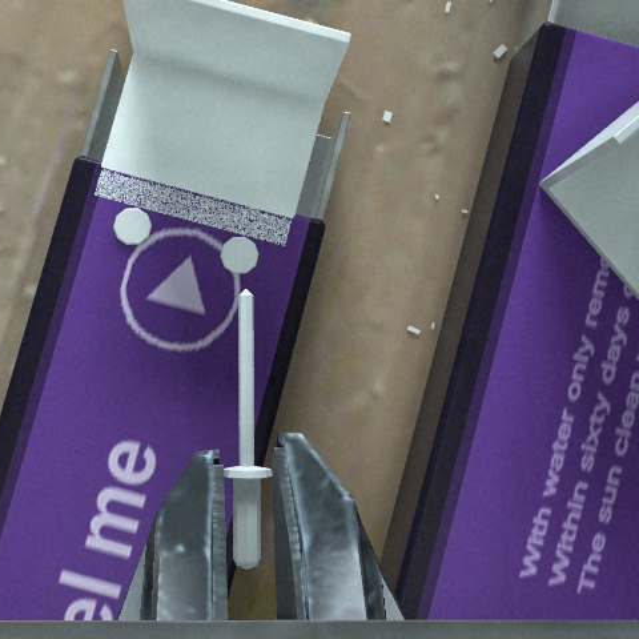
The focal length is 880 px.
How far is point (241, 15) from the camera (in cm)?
15.5
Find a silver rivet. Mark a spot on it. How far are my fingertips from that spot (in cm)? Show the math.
Where the fingertips would meet: at (246, 452), depth: about 13.1 cm
Silver rivet: at (241, 507), depth: about 12.7 cm
Ahead = object depth - fingertip depth = 12.7 - 13.1 = -0.4 cm
Right of the fingertips: about -0.1 cm
Down from the fingertips: about 0.7 cm
Total distance = sqrt(ahead^2 + right^2 + down^2) = sqrt((-0.4)^2 + (-0.1)^2 + 0.7^2) = 0.8 cm
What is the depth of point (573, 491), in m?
0.180
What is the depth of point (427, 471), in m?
0.180
